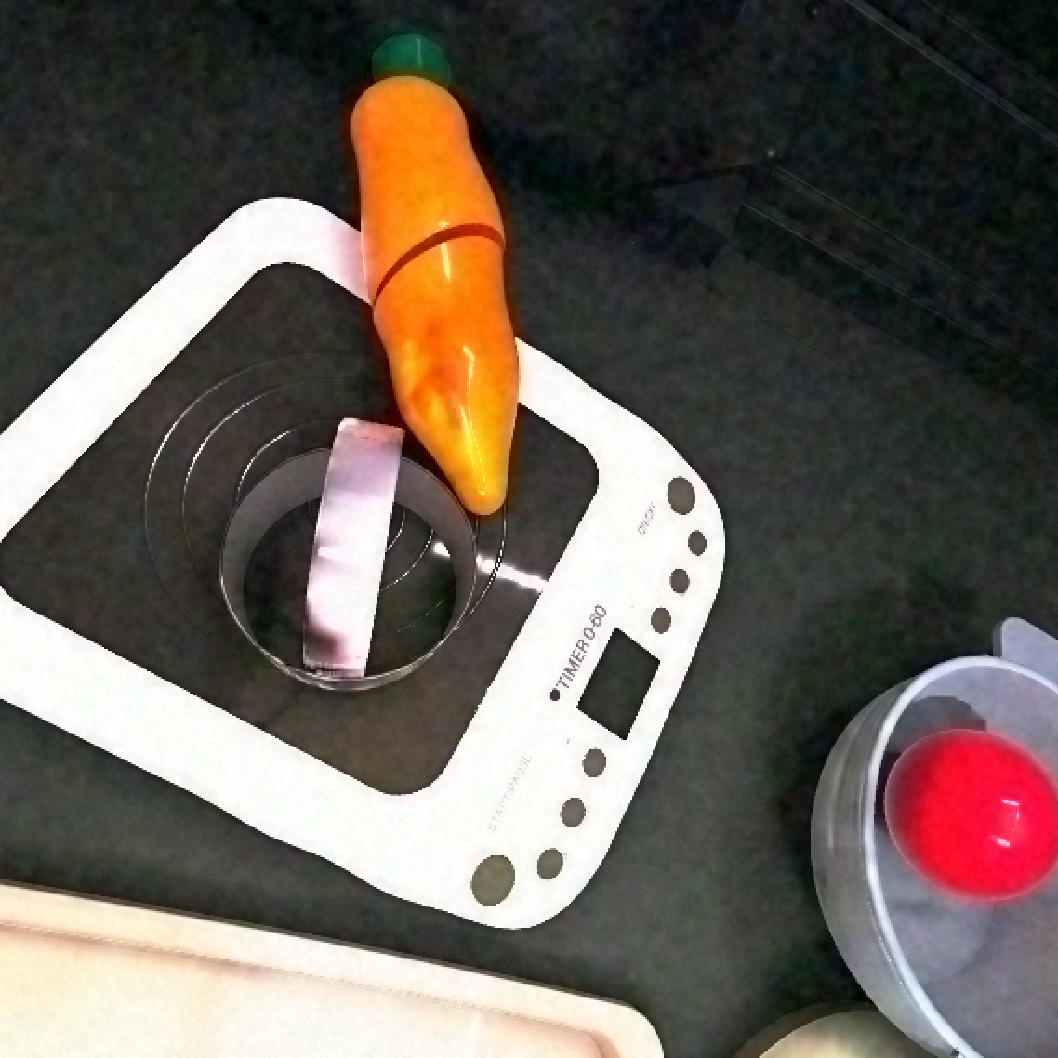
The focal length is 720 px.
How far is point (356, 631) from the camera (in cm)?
12.7
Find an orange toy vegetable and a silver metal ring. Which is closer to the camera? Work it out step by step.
Orange toy vegetable: pixel (424, 317), depth: about 17.6 cm
Silver metal ring: pixel (344, 551), depth: about 12.0 cm
Comparison: 12.0 < 17.6
Answer: silver metal ring
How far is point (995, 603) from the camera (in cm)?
30.8
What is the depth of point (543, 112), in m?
0.25
